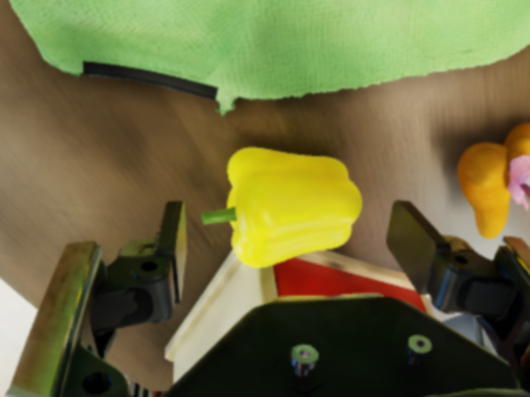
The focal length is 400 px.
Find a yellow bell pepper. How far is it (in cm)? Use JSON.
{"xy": [293, 220], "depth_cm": 15.2}
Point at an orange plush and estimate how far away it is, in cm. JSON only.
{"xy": [487, 190], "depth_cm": 16.1}
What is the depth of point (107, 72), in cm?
14.4
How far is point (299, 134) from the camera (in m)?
0.173
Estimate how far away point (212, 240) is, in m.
0.219
